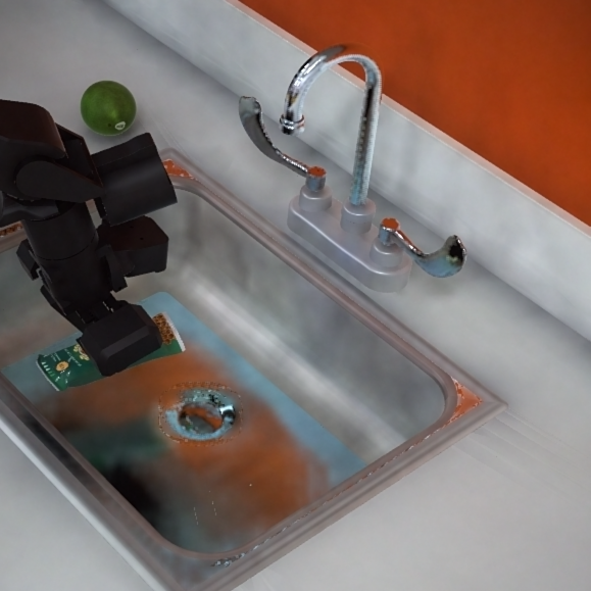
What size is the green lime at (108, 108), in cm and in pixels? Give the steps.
Actual size ≈ 5.9 cm
Edges: (80, 108), (136, 108)
Size in pixels = 136 - 80 = 56 px
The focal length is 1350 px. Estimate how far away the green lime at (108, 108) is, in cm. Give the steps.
Depth = focal length × actual size / size in pixels = 1350 × 5.9 / 56 = 142.2 cm
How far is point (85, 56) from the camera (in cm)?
156.2
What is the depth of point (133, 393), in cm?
132.5
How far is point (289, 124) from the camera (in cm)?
116.9
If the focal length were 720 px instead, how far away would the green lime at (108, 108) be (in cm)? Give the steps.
Depth = focal length × actual size / size in pixels = 720 × 5.9 / 56 = 75.9 cm
